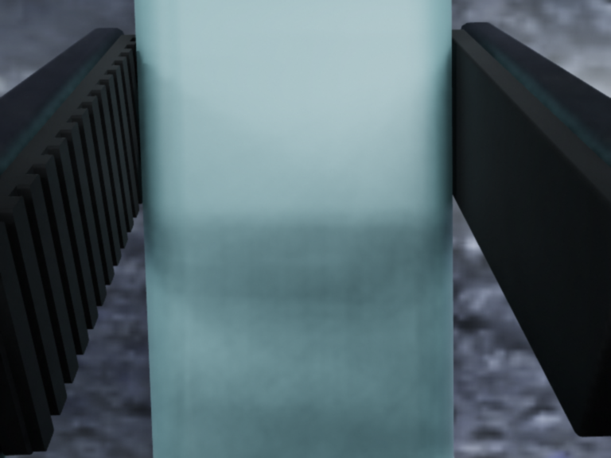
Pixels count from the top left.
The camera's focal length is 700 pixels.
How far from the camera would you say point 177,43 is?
about 91 millimetres
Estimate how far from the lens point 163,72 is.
about 91 millimetres
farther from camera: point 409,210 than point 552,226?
yes
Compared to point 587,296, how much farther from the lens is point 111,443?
about 80 millimetres
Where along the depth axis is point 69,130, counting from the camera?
about 66 millimetres
